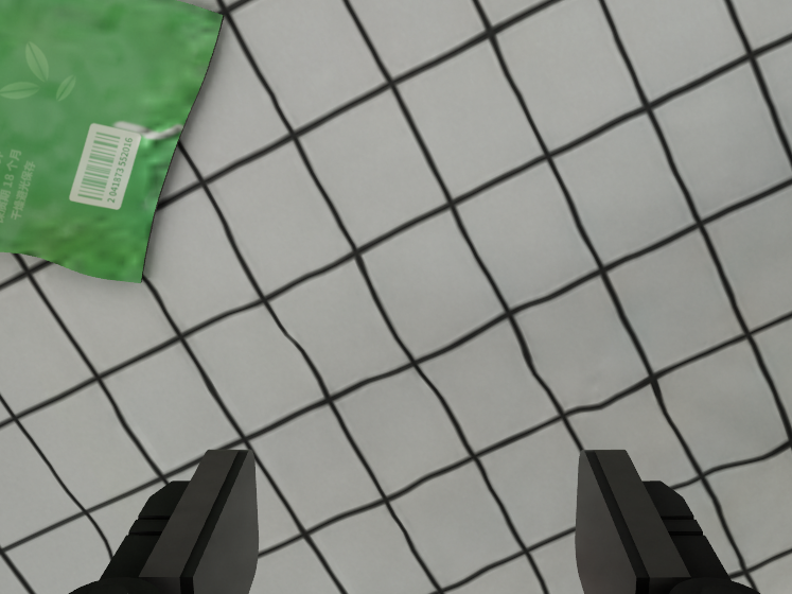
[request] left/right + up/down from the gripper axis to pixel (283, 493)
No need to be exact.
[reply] Left by 5 cm and down by 10 cm.
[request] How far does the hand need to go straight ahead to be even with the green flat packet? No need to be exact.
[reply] 18 cm.
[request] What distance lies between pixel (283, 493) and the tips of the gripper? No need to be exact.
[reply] 22 cm.
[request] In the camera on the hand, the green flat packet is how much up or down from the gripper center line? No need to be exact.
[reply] Up by 5 cm.
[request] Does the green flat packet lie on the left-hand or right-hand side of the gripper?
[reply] Left.
